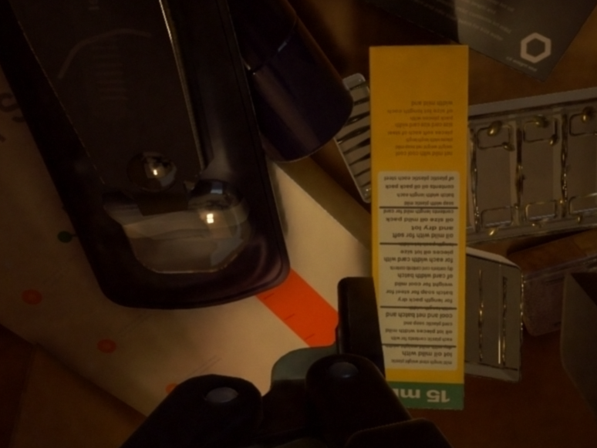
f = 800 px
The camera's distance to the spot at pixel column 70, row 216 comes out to 23.8 cm.
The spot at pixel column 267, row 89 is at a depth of 22.8 cm.
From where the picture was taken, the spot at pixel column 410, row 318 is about 22.3 cm away.
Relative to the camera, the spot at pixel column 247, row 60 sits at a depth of 22.2 cm.
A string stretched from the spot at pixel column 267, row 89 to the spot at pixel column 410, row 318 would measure 7.7 cm.
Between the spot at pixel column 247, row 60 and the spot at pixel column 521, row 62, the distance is 8.4 cm.
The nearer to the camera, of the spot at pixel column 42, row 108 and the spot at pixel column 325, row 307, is the spot at pixel column 42, row 108.
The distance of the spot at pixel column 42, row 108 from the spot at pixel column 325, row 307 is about 11.8 cm.
